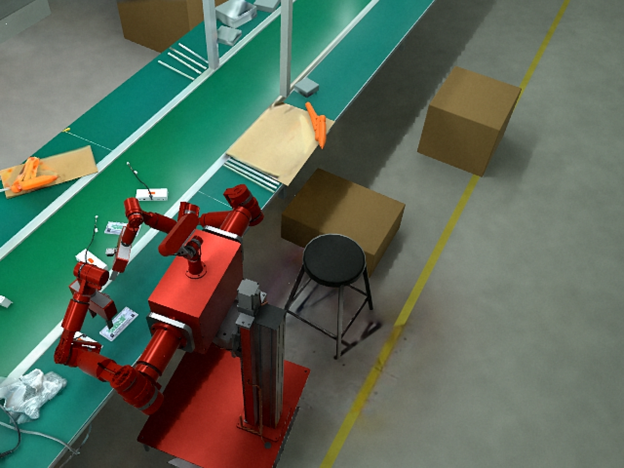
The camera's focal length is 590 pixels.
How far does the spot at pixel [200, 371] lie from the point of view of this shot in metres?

Roughly 2.63 m

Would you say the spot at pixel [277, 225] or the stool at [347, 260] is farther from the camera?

The spot at pixel [277, 225]

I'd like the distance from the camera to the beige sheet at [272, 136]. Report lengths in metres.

Roughly 2.89 m

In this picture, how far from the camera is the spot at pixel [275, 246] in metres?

Roughly 3.46 m

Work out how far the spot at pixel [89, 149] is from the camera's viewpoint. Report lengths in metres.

Roughly 2.76 m

